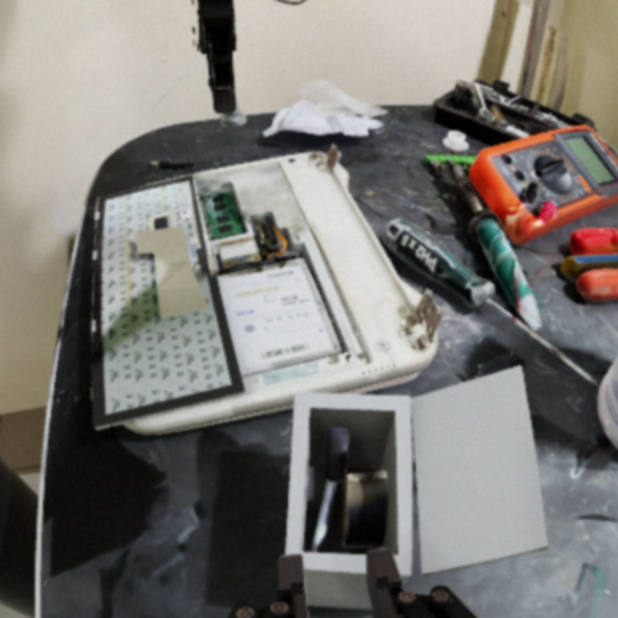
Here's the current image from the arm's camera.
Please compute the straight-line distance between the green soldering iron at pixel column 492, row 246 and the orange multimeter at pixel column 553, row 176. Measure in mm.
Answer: 116
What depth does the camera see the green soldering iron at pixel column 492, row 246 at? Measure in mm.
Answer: 419
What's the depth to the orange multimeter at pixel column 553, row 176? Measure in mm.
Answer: 454
